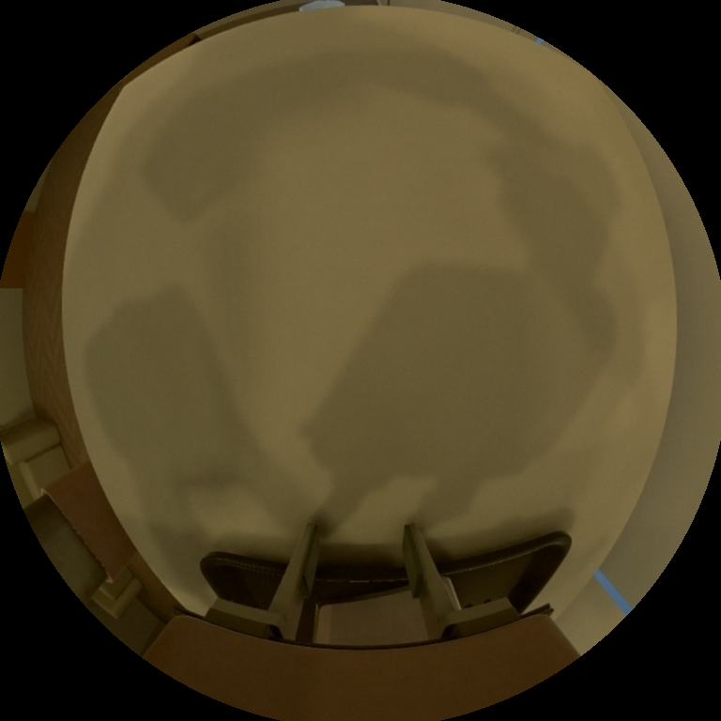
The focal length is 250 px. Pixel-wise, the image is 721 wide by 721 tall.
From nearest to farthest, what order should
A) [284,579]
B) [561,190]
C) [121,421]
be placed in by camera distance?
[284,579] → [561,190] → [121,421]

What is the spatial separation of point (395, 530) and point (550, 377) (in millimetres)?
130

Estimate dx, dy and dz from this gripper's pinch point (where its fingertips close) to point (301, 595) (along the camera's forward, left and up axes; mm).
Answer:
(-46, 28, -4)

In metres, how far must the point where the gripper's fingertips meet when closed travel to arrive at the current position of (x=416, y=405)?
0.090

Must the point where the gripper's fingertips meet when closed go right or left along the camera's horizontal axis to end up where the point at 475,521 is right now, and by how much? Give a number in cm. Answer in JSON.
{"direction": "right", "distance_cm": 7.5}

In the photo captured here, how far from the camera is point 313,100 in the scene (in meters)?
0.093

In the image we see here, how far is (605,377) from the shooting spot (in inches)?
4.63

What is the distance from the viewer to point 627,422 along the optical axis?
12.3 centimetres

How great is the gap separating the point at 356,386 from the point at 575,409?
0.141m

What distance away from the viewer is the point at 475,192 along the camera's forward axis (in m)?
0.103

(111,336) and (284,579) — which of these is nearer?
(284,579)

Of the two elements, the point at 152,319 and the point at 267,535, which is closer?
the point at 152,319

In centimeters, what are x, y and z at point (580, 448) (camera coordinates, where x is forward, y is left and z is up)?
(12.5, -15.6, -6.2)

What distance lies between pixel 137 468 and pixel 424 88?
1.094 ft

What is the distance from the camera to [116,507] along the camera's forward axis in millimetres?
138

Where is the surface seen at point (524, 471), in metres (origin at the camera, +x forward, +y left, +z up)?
(0.126, -0.103, -0.070)

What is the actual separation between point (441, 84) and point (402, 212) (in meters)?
0.117

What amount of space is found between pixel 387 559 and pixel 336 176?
0.231 metres

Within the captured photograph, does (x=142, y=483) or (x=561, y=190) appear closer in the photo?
(x=561, y=190)

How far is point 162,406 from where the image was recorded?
12.0cm

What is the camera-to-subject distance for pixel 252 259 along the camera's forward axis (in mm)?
109

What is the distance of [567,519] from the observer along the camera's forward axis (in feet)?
0.446

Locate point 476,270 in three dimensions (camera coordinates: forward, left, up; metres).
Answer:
(0.110, -0.056, 0.044)

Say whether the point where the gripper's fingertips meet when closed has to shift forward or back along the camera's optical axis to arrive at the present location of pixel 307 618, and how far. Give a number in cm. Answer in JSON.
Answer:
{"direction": "forward", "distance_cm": 2.3}

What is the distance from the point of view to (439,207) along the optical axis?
0.105 metres

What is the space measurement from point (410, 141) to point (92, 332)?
248mm

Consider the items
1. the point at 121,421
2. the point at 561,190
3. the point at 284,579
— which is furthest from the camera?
the point at 121,421
